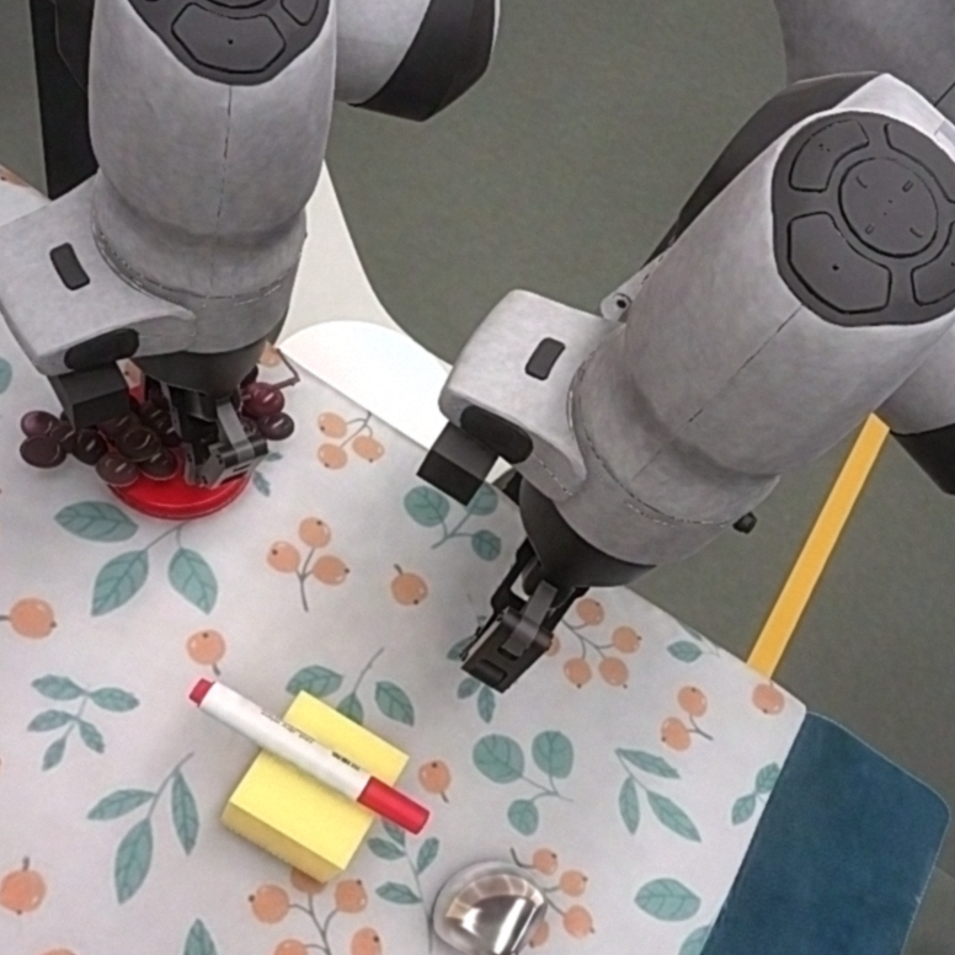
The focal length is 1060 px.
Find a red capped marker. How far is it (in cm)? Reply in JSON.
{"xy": [235, 715], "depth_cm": 55.3}
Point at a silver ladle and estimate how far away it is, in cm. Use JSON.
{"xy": [485, 892], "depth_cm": 61.6}
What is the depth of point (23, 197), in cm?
71.3
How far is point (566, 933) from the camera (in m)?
0.657
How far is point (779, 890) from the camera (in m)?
0.719
